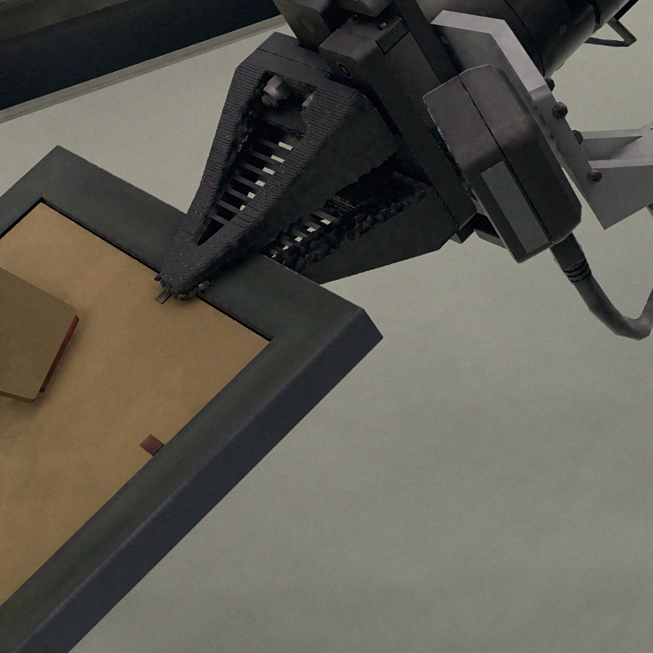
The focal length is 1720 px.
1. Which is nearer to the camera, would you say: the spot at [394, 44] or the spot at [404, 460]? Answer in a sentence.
Depth-wise, of the spot at [394, 44] and the spot at [404, 460], the nearer is the spot at [394, 44].
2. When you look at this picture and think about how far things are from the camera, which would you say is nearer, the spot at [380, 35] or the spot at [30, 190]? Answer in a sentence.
In this photo, of the spot at [380, 35] and the spot at [30, 190], the one closer to the camera is the spot at [380, 35].
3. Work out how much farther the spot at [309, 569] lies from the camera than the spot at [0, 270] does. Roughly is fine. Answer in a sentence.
Measured from the camera, the spot at [309, 569] sits behind the spot at [0, 270] by 3 inches.
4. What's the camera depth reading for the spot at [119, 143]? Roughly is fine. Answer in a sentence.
The distance from the camera to the spot at [119, 143] comes out to 34 inches.
